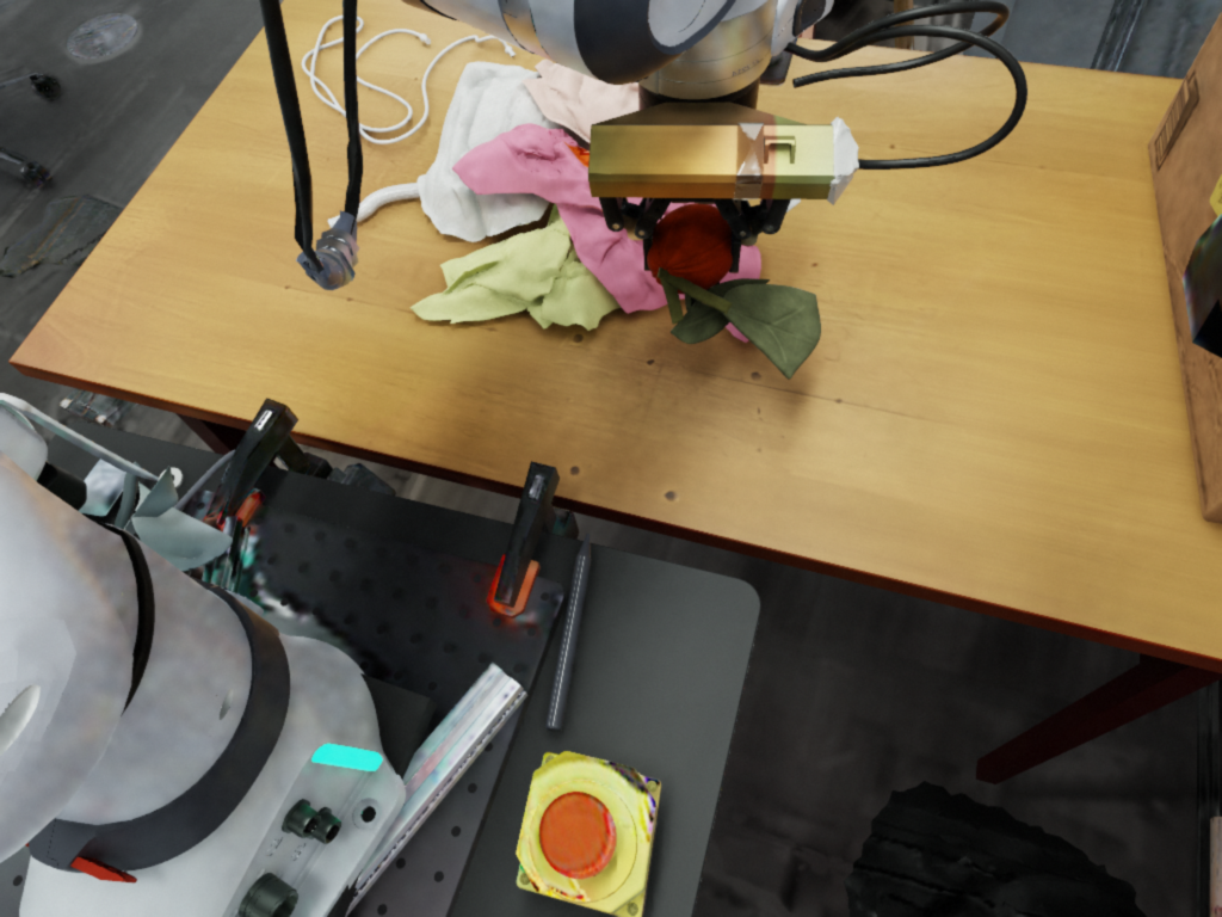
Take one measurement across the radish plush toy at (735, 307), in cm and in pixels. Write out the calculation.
Actual size ≈ 14.6 cm
Opposite edges: (652, 234), (801, 365)
Size in the image = √((801 − 652)² + (365 − 234)²) = 198 px
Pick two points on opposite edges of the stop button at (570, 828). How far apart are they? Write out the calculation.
Actual size ≈ 7.1 cm
Opposite edges: (523, 818), (653, 847)
Size in the image = √((653 − 523)² + (847 − 818)²) = 133 px
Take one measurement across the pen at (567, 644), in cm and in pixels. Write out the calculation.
Actual size ≈ 13.9 cm
Opposite edges: (553, 731), (587, 533)
Size in the image = √((587 − 553)² + (731 − 533)²) = 201 px
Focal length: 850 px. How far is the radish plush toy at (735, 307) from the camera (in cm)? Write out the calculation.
Depth = focal length × actual size / size in the image = 850 × 14.6 / 198 = 62.7 cm
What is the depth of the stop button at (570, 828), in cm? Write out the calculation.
Depth = focal length × actual size / size in the image = 850 × 7.1 / 133 = 45.4 cm
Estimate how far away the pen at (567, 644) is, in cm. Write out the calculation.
Depth = focal length × actual size / size in the image = 850 × 13.9 / 201 = 58.8 cm
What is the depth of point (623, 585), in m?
0.60
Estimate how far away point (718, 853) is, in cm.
131.7
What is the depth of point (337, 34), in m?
0.99
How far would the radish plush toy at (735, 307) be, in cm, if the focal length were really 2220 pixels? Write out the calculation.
Depth = focal length × actual size / size in the image = 2220 × 14.6 / 198 = 163.7 cm
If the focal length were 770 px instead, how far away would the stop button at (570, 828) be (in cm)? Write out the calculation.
Depth = focal length × actual size / size in the image = 770 × 7.1 / 133 = 41.1 cm
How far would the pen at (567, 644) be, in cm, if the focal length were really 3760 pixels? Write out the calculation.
Depth = focal length × actual size / size in the image = 3760 × 13.9 / 201 = 260.0 cm
